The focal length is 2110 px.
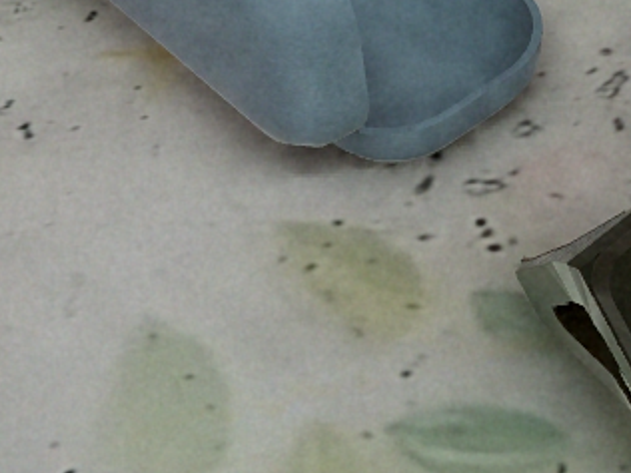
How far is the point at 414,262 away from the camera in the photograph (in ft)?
1.529

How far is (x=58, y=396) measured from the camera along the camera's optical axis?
1.488ft

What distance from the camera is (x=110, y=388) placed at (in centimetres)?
45.3

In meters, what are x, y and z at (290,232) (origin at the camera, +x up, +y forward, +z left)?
(0.001, 0.476, 0.006)

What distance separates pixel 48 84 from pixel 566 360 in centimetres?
15.4

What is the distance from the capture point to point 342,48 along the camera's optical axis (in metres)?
0.433

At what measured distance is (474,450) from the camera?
1.415 feet

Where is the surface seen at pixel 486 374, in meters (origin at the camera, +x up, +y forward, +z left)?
(-0.029, 0.444, -0.036)

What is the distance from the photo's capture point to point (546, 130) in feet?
1.599

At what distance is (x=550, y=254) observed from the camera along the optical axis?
0.426 metres

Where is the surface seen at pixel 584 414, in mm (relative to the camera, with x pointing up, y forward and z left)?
(-36, 434, -55)

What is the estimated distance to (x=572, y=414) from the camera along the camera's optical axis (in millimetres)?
434

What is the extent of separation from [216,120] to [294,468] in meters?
0.104

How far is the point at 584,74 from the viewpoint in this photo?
498mm
